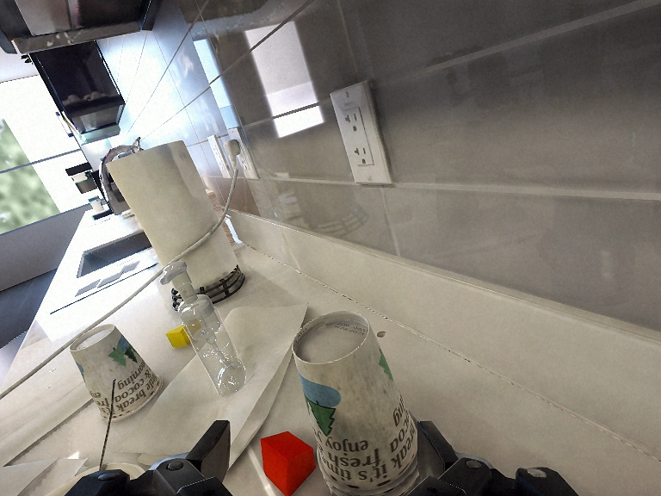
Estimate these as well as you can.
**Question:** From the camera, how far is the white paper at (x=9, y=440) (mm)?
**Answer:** around 529 mm

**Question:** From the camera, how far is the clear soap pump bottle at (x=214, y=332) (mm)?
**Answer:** around 468 mm

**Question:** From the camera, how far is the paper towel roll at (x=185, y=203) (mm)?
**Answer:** around 712 mm

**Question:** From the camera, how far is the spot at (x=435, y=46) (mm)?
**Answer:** around 299 mm

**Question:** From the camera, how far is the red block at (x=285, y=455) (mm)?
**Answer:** around 333 mm

